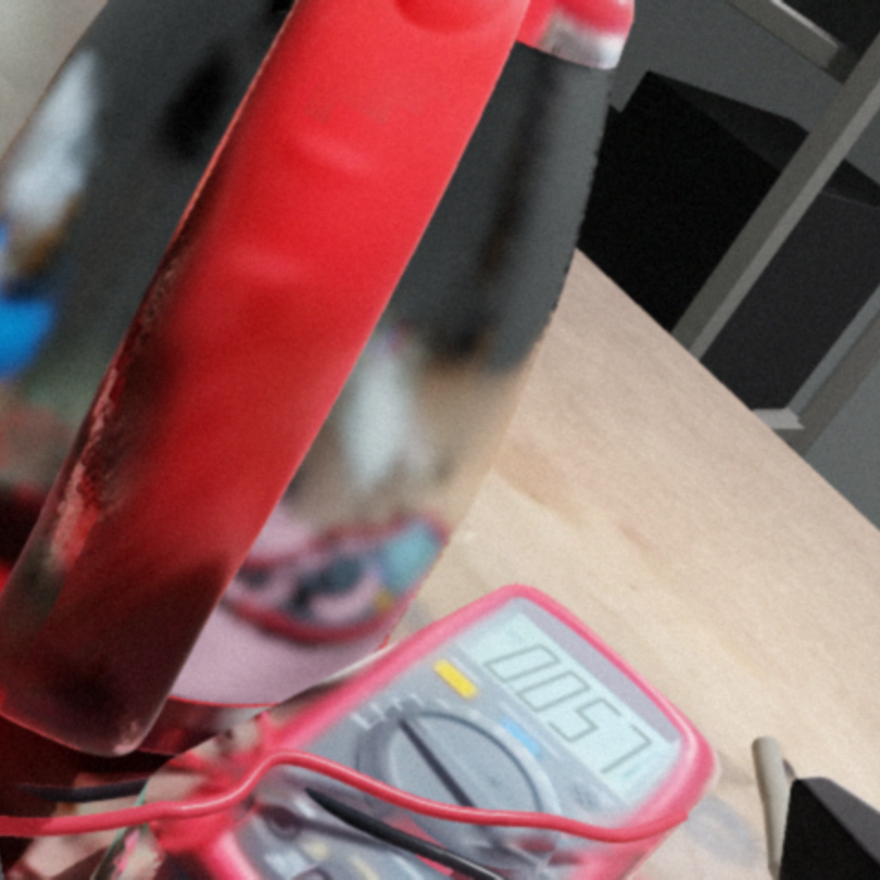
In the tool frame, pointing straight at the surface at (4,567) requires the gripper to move down.
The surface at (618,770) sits 0.271 metres from the gripper's fingertips.
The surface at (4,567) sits 0.225 metres from the gripper's fingertips.
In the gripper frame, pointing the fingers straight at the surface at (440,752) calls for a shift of 0.012 metres right and 0.133 metres down.
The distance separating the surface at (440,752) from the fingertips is 0.222 metres.
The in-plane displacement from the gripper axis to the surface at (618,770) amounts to 0.063 metres right and 0.164 metres down.
